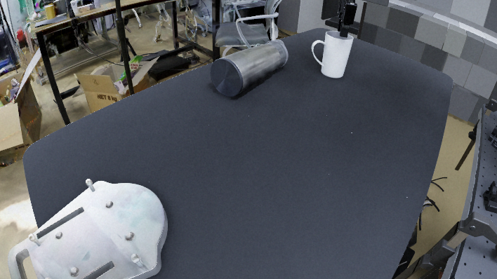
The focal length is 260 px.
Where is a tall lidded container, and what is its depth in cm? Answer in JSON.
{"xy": [229, 84], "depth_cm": 60.9}
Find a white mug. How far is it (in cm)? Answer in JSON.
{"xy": [334, 42], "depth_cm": 69.7}
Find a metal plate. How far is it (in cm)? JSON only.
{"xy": [135, 221], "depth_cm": 31.5}
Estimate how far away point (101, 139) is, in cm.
47.2
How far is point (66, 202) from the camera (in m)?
0.34
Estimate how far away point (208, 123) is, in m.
0.55
